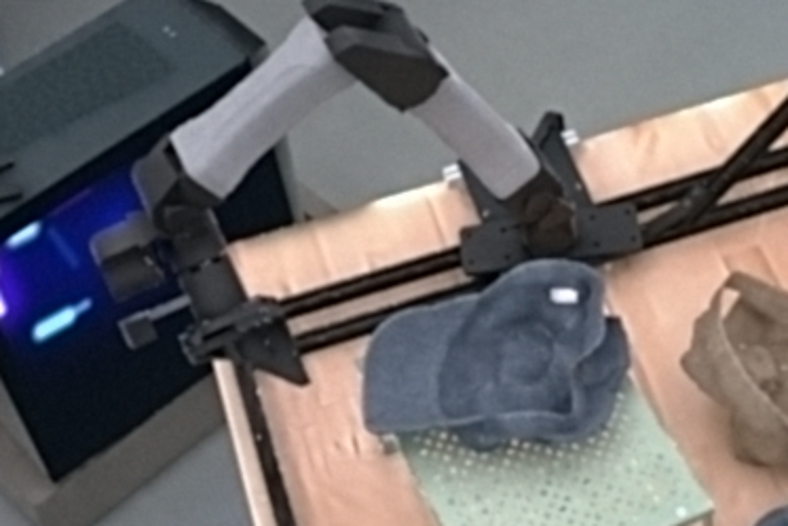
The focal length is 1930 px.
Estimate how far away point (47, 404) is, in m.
2.816
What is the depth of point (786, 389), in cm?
200.2
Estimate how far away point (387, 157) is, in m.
3.484
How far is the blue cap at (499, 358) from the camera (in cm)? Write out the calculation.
Physical size: about 25.8 cm
Opposite edges: (363, 374), (629, 343)
Size in pixels = sqrt((629 - 363)^2 + (374 - 343)^2) = 268 px
Distance from the camera = focal length * physical size / size in pixels = 1930 * 25.8 / 268 = 185.8 cm
